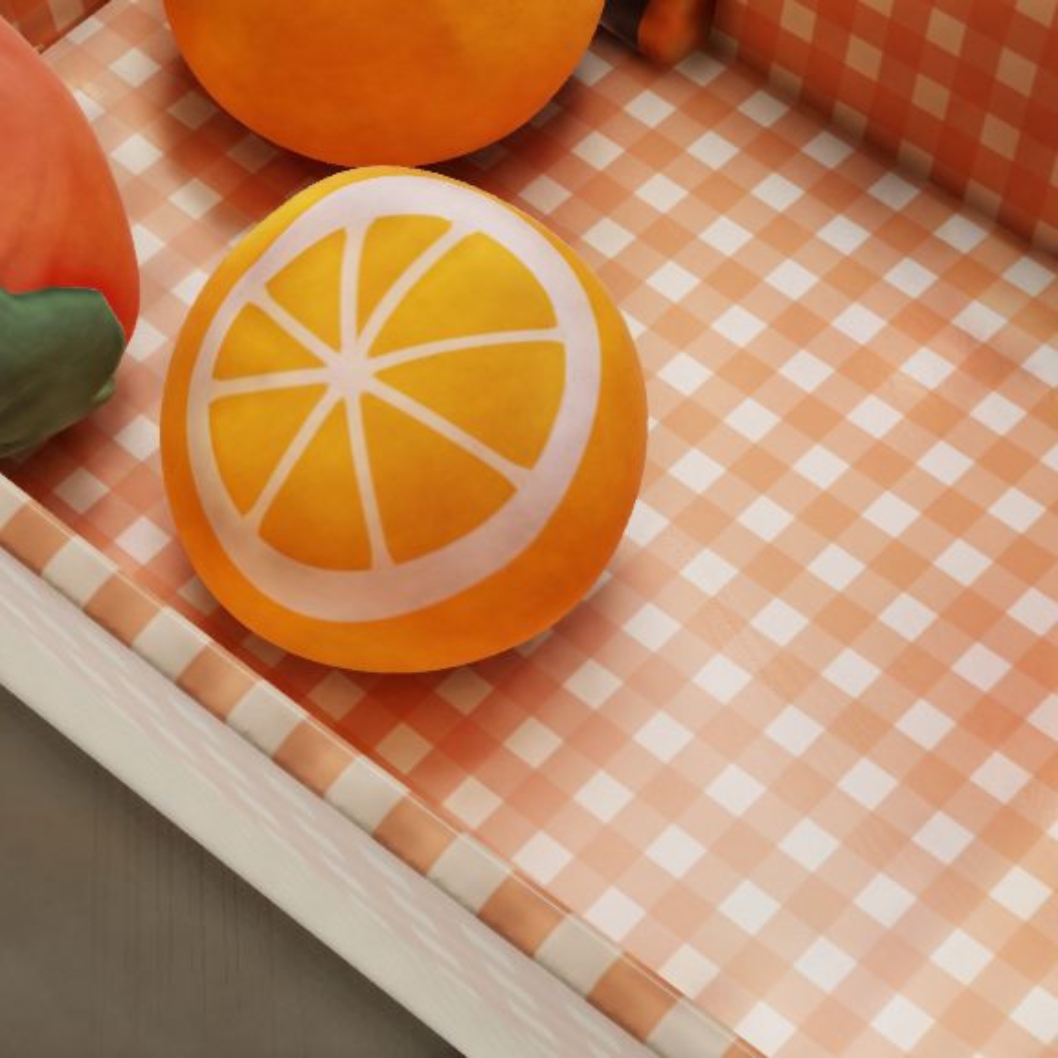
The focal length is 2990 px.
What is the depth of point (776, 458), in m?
0.359
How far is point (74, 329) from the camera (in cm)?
33.7
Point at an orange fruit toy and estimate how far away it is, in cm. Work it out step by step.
Position in the image: (338, 480)
Edges: (292, 652), (514, 207)
Size in the image = √((514 − 292)² + (652 − 207)²) = 497 px
Physical size ≈ 5.4 cm
Distance = focal length × physical size / size in the image = 2990 × 5.4 / 497 = 32.5 cm
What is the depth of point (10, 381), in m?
0.334
